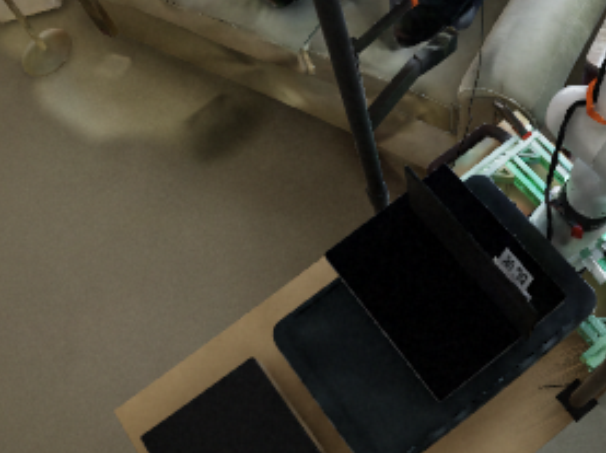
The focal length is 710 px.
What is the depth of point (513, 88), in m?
1.64
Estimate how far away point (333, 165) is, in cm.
245.5
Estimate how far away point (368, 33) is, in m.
1.48
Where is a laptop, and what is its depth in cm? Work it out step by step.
Position in the image: (447, 318)
Edge pixels: (380, 212), (505, 351)
Apparent span = sqrt((505 - 380)^2 + (351 - 212)^2) = 187 px
Physical span ≈ 34.6 cm
Distance = focal length * physical span / apparent span = 710 * 34.6 / 187 = 131.4 cm
